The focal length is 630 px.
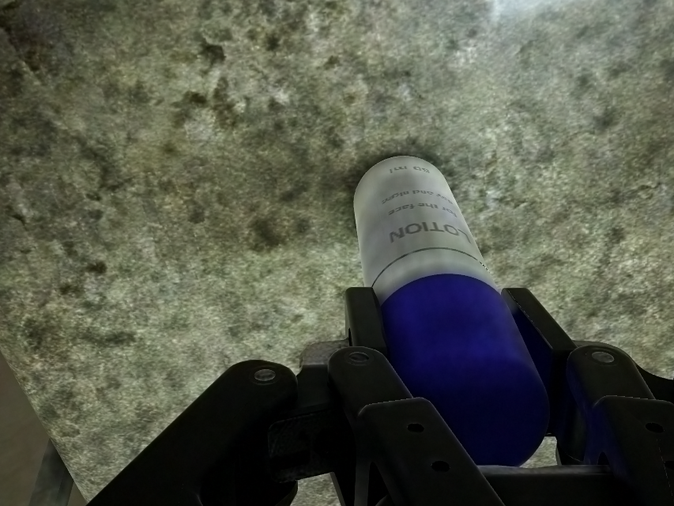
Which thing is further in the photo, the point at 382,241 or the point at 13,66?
the point at 13,66

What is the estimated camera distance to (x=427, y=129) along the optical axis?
225mm

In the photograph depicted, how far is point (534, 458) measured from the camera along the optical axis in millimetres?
304

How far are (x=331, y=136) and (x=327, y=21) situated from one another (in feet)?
0.13

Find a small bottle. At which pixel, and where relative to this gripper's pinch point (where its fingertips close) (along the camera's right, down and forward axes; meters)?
[412, 222], offset (-0.005, -0.027, 0.007)

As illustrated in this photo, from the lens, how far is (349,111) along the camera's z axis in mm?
220

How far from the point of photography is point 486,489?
3.25 inches

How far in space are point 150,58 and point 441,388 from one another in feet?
0.49

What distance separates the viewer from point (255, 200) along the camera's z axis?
234mm

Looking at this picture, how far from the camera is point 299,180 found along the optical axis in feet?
0.76

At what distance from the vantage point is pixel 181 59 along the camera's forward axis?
20.9cm

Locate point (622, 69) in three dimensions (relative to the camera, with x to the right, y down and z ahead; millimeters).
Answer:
(97, -63, 218)

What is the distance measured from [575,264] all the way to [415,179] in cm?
9.0

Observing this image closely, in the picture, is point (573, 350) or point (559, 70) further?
point (559, 70)

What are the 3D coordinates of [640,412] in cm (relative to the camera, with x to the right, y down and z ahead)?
(4.7, 2.5, 10.0)

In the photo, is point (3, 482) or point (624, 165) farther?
point (3, 482)

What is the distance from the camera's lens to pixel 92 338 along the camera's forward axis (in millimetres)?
259

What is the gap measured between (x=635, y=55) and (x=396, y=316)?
138mm
